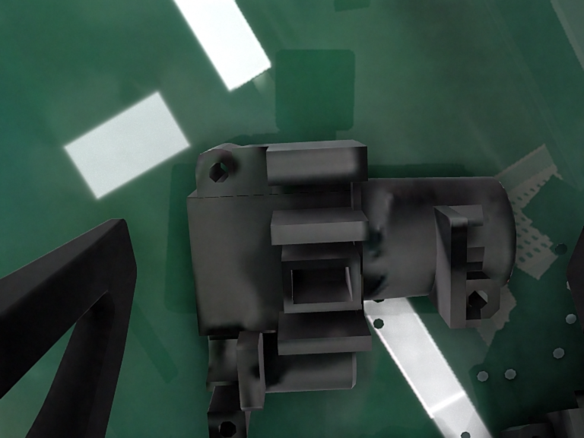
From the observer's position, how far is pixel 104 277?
9.1 centimetres

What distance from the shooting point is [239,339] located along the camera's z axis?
0.111 metres

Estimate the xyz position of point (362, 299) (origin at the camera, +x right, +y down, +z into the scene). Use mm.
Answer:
(14, 16, 109)

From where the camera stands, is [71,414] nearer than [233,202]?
Yes

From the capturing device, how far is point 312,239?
3.77 inches

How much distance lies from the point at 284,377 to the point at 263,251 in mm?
31

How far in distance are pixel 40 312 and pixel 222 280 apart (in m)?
0.046

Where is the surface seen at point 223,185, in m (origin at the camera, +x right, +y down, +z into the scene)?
(-0.014, -0.007, 0.108)

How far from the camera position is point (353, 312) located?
0.111 meters

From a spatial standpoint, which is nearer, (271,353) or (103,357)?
(103,357)

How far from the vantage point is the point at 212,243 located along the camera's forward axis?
0.111m

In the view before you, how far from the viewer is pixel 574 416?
0.409 feet

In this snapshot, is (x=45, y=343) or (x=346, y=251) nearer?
(x=45, y=343)

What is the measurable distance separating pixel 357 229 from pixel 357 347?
23mm

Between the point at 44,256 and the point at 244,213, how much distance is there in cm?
4.1

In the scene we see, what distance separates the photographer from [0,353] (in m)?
0.061

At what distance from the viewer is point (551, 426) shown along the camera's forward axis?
0.436 feet
